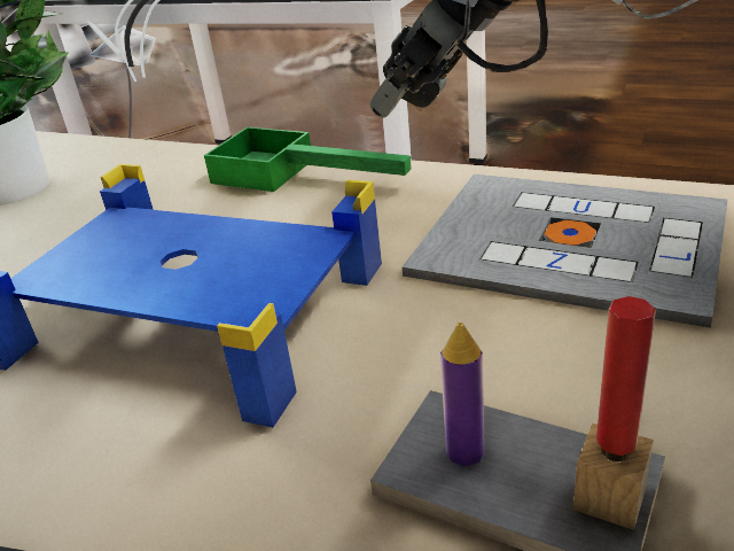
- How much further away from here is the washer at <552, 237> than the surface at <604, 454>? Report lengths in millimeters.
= 244
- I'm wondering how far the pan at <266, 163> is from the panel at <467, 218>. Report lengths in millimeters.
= 225
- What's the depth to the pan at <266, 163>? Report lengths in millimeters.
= 738
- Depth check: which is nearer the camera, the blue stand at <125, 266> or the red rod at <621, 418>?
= red rod
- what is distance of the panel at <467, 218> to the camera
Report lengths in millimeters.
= 643
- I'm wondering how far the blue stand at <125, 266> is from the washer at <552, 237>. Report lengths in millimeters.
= 346
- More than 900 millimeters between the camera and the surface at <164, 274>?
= No
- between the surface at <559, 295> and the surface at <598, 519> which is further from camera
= surface at <559, 295>
